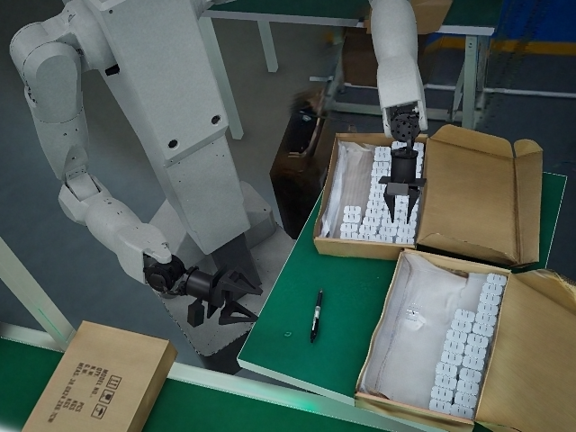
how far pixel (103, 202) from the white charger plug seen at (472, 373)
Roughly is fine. ~3 feet.
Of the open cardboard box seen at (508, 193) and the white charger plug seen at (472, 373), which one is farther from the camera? The open cardboard box.
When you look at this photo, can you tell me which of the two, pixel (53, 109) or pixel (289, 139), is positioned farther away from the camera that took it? Pixel (289, 139).
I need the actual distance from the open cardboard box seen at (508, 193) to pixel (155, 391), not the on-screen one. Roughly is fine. ~3 feet.
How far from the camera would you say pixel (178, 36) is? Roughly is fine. ~4 feet.
